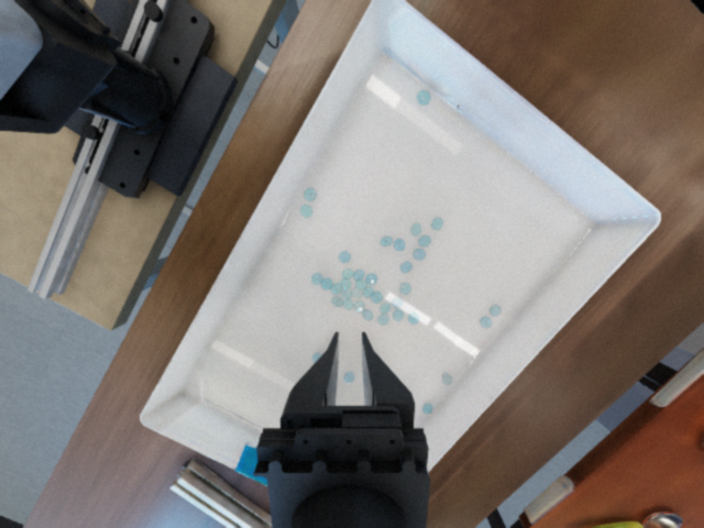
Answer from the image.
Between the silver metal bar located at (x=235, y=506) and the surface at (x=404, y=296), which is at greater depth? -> silver metal bar located at (x=235, y=506)
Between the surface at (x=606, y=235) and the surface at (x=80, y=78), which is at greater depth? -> surface at (x=606, y=235)
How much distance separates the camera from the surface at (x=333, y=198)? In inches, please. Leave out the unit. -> 8.3
